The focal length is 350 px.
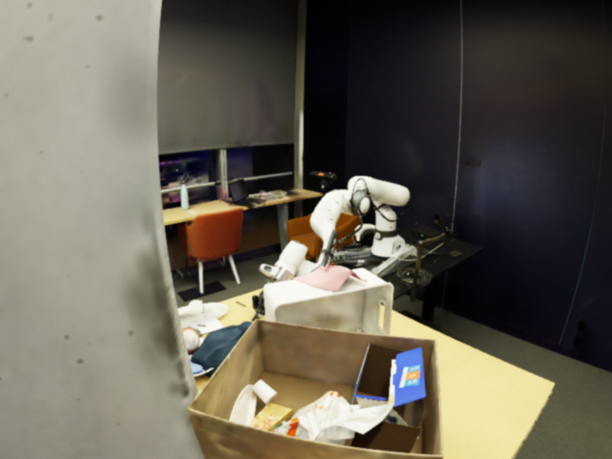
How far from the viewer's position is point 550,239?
194.5 cm

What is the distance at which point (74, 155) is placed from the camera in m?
0.404

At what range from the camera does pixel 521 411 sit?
2.583 ft

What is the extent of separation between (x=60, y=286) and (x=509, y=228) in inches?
98.66

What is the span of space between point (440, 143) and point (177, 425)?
8.228ft

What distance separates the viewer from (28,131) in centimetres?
35.4

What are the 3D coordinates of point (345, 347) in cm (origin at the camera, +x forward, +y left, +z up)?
(84.4, -9.7, -29.7)

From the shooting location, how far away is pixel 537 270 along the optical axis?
6.728 feet

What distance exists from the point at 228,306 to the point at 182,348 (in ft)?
2.901

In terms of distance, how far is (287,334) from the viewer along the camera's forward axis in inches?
34.67

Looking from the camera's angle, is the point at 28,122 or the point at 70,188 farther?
the point at 70,188

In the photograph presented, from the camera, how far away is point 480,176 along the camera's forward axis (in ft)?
7.467

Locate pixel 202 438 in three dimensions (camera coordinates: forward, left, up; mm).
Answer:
(597, 217, -415)

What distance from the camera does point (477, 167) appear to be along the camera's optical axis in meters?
2.283

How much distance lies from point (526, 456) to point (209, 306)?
5.584 feet

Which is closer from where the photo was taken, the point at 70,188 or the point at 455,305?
the point at 70,188
